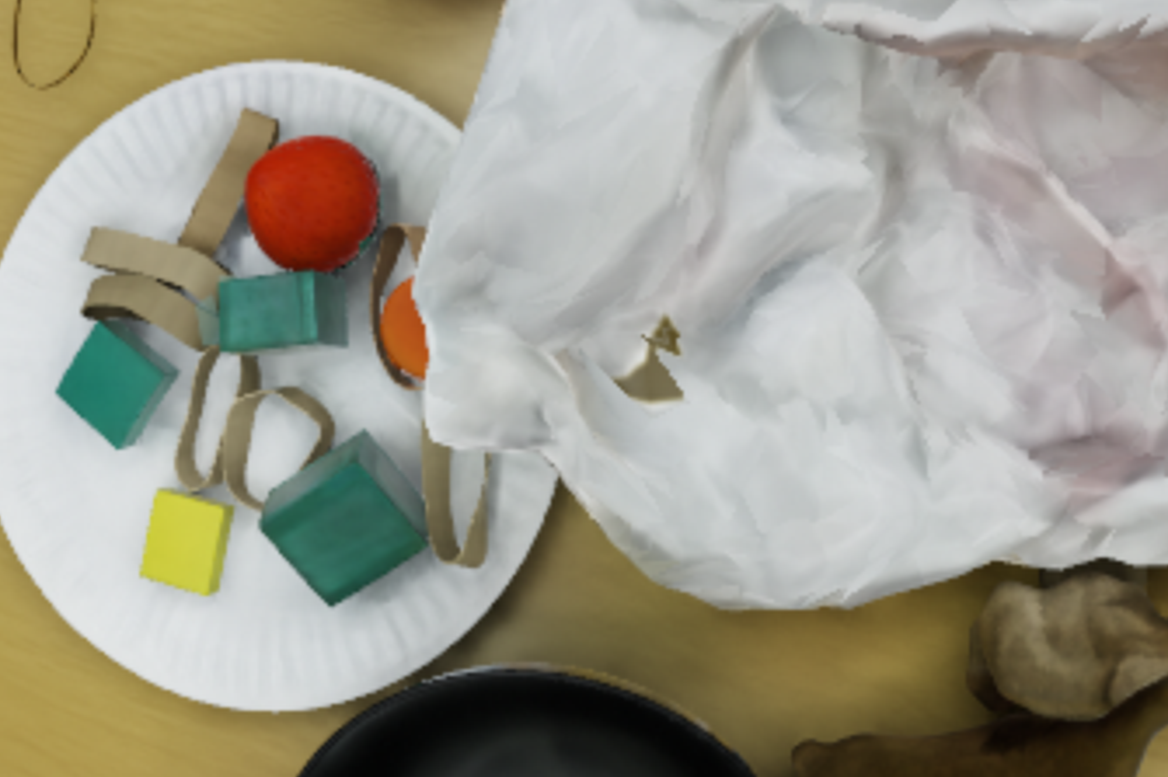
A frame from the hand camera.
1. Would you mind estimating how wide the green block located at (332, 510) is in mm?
around 48 mm
